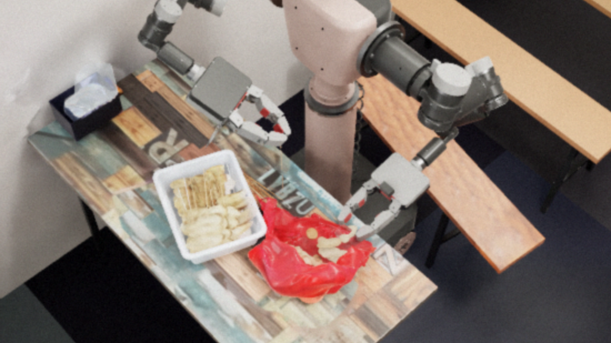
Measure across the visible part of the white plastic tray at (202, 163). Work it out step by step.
Physical size ≈ 30.3 cm
Edges: (192, 159), (229, 253)
Apparent size = √((229 - 192)² + (253 - 159)²) = 101 px
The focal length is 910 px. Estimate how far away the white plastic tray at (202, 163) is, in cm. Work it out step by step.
Depth = focal length × physical size / apparent size = 910 × 30.3 / 101 = 273.0 cm
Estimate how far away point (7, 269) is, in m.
3.12
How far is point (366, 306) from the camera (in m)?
2.49
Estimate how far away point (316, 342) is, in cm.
242.4
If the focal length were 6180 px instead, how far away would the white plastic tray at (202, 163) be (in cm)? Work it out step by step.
Depth = focal length × physical size / apparent size = 6180 × 30.3 / 101 = 1854.0 cm
